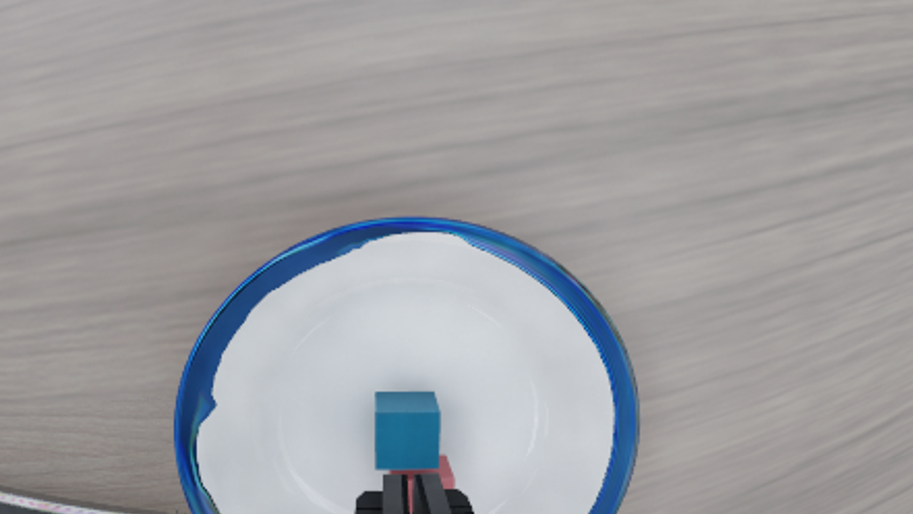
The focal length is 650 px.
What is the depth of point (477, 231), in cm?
18.0
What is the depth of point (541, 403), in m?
0.208
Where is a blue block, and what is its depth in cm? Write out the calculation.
Position in the image: (421, 434)
Opposite edges: (374, 431), (440, 431)
Size in pixels = 440 − 374 = 66 px
Physical size ≈ 2.0 cm
Depth = focal length × physical size / size in pixels = 650 × 2.0 / 66 = 19.7 cm
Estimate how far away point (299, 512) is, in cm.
20.5
